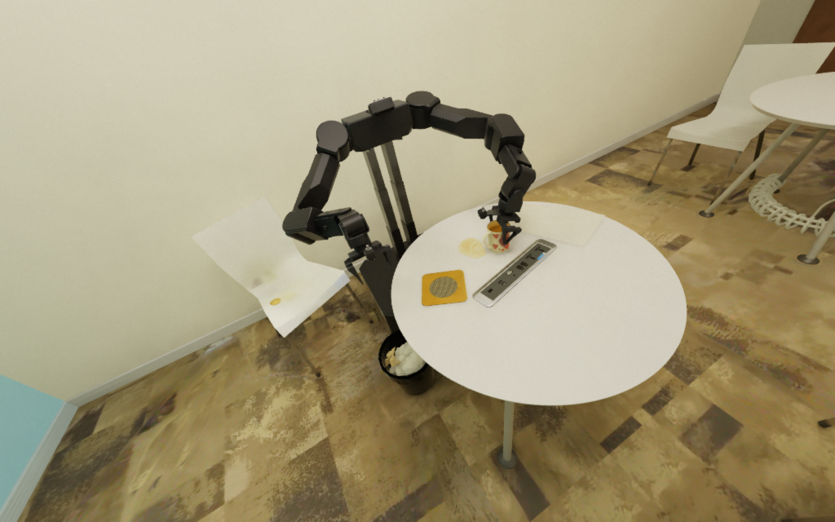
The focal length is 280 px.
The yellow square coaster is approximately 15.3 centimetres in width.
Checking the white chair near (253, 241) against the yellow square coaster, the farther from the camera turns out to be the white chair.
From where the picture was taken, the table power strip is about 99.2 centimetres away.
